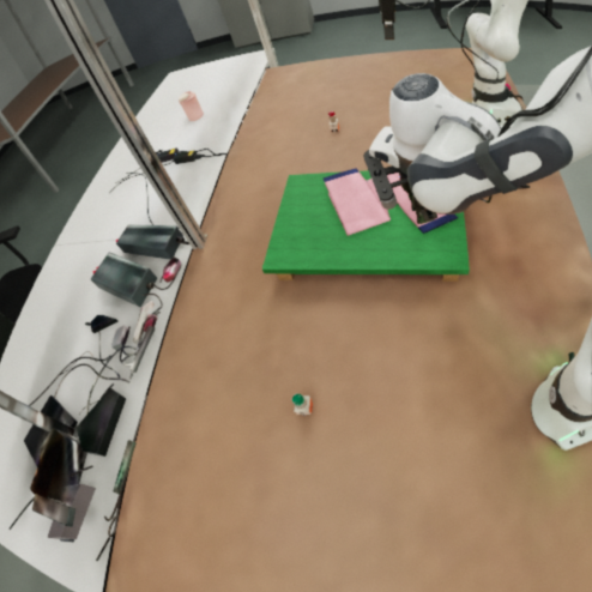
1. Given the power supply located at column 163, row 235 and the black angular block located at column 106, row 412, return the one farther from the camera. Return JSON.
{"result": "power supply"}
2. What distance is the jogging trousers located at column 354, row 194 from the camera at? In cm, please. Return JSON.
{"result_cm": 107.2}
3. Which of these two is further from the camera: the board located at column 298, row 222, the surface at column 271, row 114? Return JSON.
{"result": "surface at column 271, row 114"}
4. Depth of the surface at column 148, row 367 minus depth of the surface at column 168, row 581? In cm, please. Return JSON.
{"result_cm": 33.0}
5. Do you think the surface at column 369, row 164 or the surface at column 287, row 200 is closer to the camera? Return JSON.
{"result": "surface at column 369, row 164"}
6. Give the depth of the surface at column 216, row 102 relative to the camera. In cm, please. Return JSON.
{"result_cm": 179.1}
